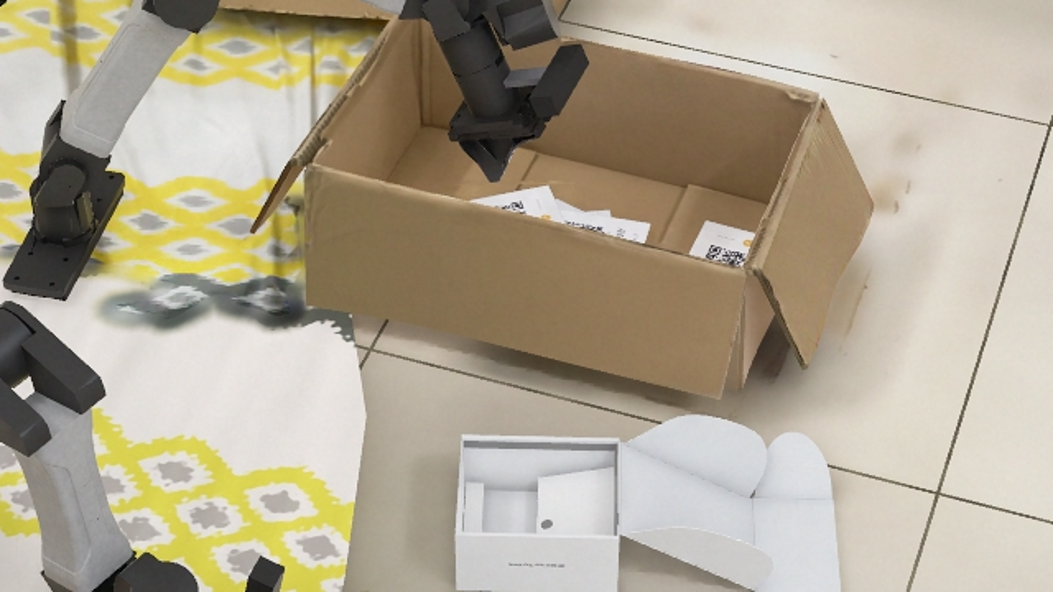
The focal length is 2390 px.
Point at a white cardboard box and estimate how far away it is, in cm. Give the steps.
Pixel: (525, 545)
Opposite edges: (457, 503), (834, 503)
Span in pixels = 834 - 457 = 377 px
Actual span ≈ 36.9 cm
Depth = focal length × actual span / span in pixels = 2390 × 36.9 / 377 = 233.9 cm
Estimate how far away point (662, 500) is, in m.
2.27
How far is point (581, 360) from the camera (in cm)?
243.0
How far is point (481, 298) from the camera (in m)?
2.44
